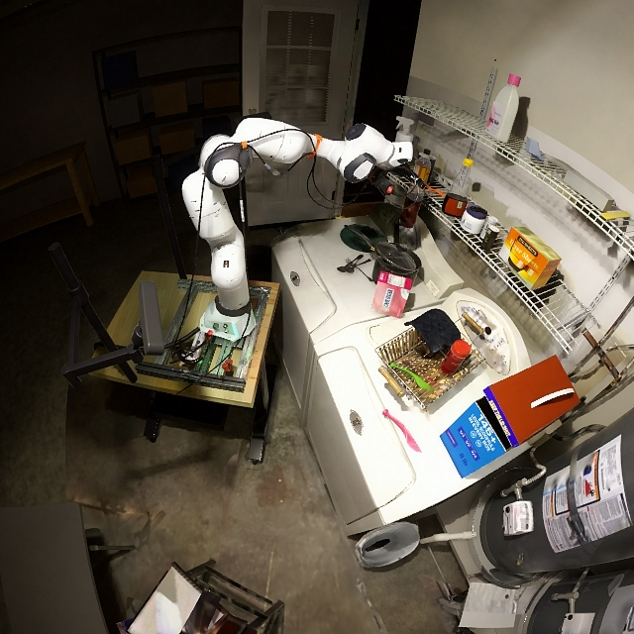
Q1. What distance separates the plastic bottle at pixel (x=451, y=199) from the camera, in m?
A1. About 1.1 m

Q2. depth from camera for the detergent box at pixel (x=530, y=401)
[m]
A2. About 0.7 m

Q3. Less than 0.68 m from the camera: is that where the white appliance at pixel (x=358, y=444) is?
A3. No

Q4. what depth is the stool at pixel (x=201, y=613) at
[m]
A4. About 0.6 m

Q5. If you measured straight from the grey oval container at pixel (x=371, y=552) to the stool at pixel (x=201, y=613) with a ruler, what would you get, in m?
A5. About 1.0 m

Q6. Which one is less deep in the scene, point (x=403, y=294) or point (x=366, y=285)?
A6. Point (x=403, y=294)

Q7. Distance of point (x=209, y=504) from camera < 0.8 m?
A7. No

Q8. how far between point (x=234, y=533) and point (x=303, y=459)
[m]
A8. About 0.6 m

